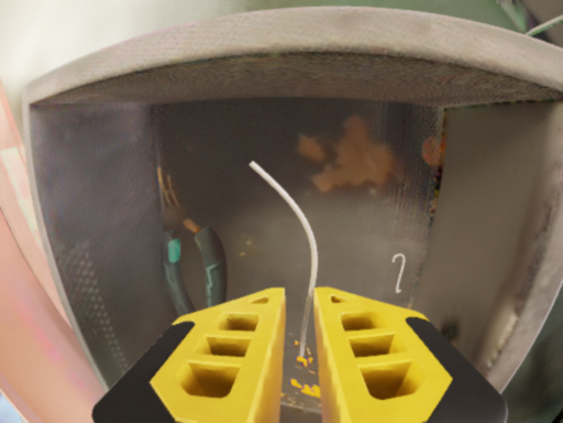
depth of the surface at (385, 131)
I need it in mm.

Around 168 mm.

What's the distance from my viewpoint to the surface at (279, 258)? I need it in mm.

Around 215 mm.

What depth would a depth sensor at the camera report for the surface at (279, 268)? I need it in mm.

Around 217 mm.

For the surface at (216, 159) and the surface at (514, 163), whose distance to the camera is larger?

The surface at (216, 159).

